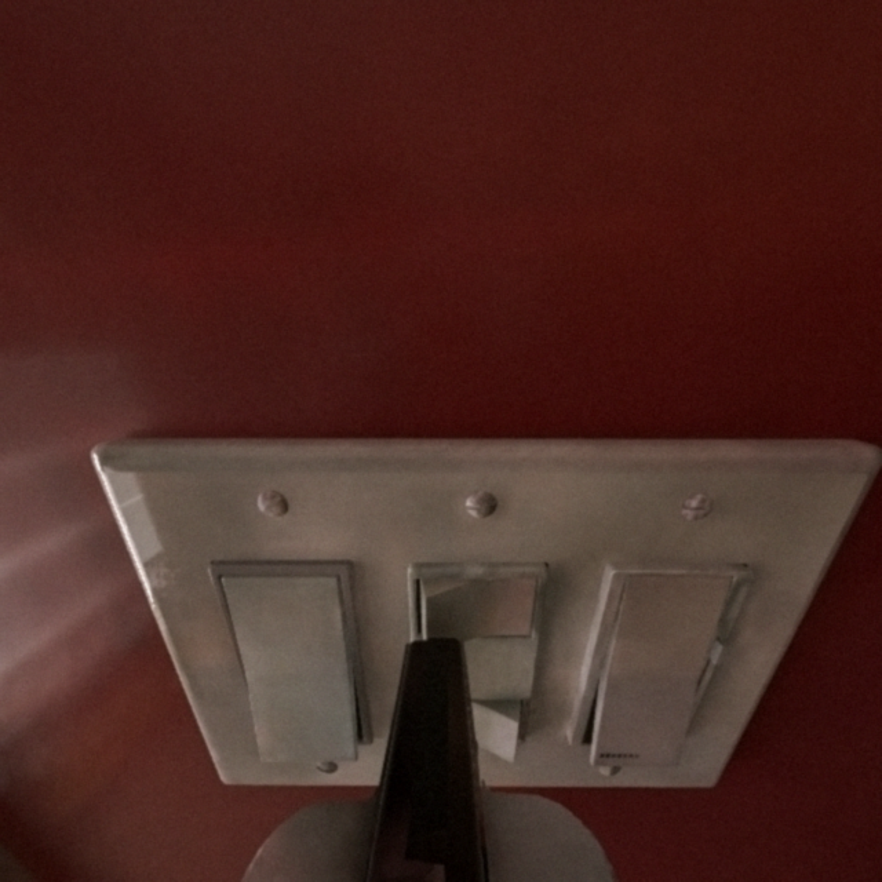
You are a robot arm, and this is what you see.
[request] 4 centimetres wide hole, the rocker switch at column 664, row 667 pass or not
Write 1 for yes and 0 for no.
[reply] 1
[request] Camera distance of the rocker switch at column 664, row 667 (centimetres)?
[reply] about 7.3 centimetres
[request] What's the straight distance from the switch at column 456, row 613 over to the rocker switch at column 664, row 667 (centimetres)?
[reply] about 5.6 centimetres
